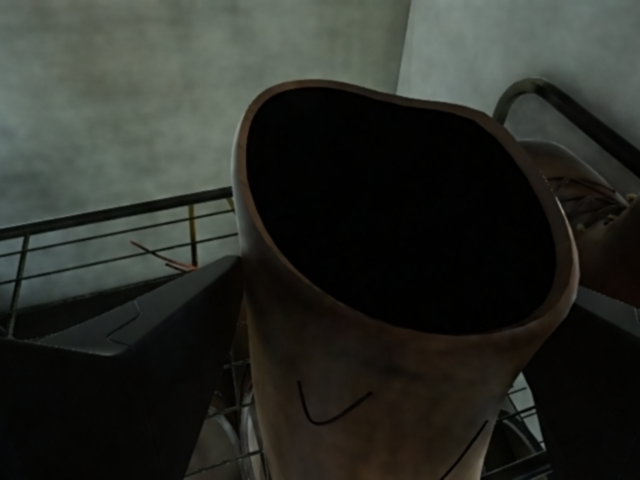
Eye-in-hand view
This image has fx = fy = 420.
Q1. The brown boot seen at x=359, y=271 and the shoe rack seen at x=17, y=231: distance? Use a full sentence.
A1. The actual distance between the brown boot seen at x=359, y=271 and the shoe rack seen at x=17, y=231 is close to 28.5cm.

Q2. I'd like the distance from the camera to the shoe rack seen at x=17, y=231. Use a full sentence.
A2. Relative to the camera, the shoe rack seen at x=17, y=231 sits at a depth of 34.4cm.

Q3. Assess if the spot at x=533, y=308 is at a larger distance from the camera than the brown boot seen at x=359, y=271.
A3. no

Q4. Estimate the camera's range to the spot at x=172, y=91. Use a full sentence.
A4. Measured from the camera, the spot at x=172, y=91 is 56.7cm away.

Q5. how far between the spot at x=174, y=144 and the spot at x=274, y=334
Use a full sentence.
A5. A string stretched from the spot at x=174, y=144 to the spot at x=274, y=334 would measure 59.8cm.

